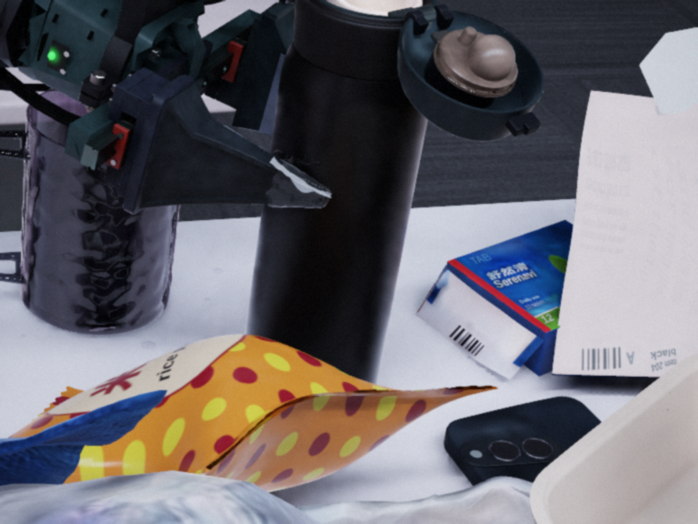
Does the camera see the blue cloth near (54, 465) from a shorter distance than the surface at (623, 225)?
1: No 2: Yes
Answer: 2
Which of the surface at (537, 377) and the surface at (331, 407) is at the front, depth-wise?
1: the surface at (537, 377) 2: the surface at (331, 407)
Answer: 2
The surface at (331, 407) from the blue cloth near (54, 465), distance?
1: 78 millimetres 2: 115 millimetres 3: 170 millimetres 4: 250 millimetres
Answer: 3
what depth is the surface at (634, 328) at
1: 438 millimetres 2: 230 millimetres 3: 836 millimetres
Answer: 3
